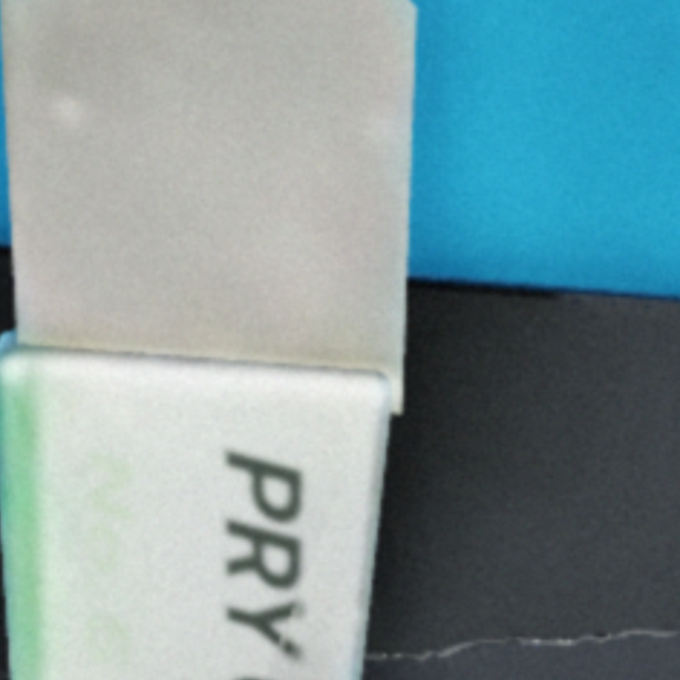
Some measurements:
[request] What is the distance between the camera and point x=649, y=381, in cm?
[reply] 11.1
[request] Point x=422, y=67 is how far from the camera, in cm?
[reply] 10.3
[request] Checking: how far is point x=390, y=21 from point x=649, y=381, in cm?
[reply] 3.7
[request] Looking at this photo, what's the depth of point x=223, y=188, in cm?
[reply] 8.8
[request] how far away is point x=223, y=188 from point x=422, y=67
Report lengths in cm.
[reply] 2.1
